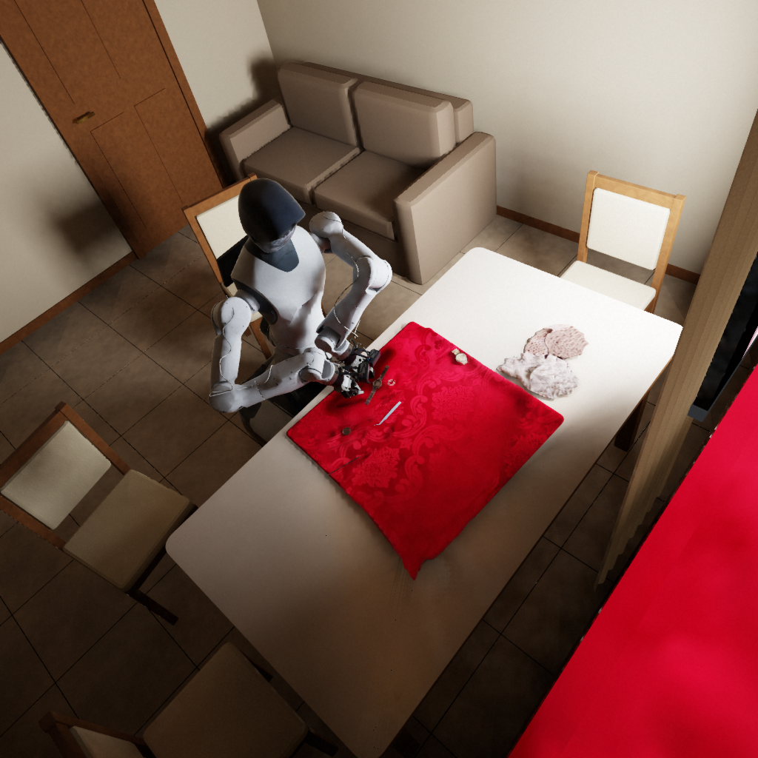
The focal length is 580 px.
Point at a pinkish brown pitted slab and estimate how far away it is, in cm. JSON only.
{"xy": [554, 339], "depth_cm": 226.5}
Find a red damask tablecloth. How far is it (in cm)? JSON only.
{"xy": [475, 407], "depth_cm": 216.9}
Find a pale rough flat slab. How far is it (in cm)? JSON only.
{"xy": [541, 371], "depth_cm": 218.0}
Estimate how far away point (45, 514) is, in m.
2.322
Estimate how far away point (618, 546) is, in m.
2.244
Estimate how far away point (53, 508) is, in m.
2.347
